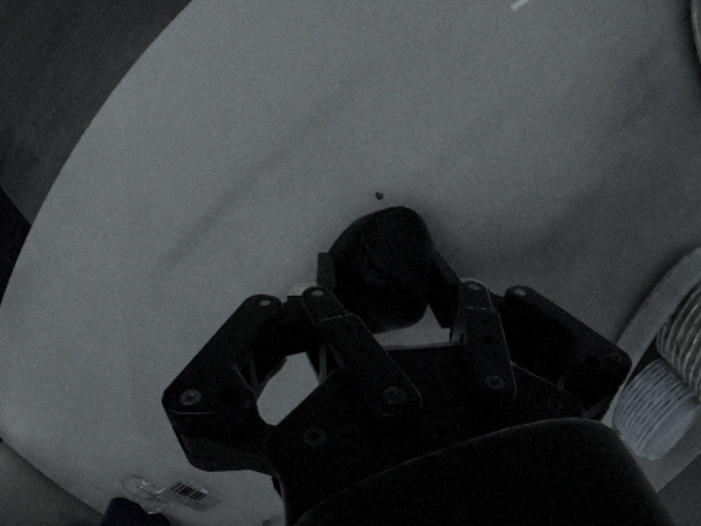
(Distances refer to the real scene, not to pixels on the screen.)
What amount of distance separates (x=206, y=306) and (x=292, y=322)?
106 millimetres

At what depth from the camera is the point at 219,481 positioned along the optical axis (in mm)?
280

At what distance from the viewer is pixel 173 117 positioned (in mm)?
153

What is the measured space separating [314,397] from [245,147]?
0.430 ft

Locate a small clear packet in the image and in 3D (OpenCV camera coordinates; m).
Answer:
(160, 488), at (-0.190, 0.239, 0.271)

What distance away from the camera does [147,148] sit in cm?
15.7

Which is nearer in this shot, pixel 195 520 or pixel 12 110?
pixel 195 520

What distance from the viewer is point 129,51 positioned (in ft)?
2.55

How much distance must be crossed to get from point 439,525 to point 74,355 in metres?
0.29

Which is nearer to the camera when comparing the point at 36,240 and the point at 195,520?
the point at 36,240

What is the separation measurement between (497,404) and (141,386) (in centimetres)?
25.4

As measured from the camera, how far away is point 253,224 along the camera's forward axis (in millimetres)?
181

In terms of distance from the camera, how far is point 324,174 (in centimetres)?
17.3

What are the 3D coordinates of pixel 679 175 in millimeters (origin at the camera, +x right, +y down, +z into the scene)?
(273, -66, 190)

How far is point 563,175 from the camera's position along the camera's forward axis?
18.4 cm

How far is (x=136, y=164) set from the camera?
6.30 inches

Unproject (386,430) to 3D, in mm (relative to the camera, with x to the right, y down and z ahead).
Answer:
(9, 38, 72)

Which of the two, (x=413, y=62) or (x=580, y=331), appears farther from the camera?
(x=413, y=62)
